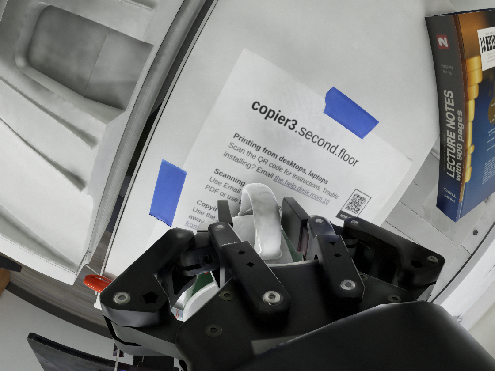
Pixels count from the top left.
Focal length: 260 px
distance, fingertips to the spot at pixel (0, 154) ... 220 mm
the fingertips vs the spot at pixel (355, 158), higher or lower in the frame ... lower
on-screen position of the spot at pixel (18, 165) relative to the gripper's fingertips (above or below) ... above
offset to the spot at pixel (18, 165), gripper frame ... 193 mm left, 29 mm up, 19 mm forward
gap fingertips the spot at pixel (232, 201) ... 66 mm
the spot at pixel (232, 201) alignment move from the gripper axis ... 9 mm left, 18 mm down
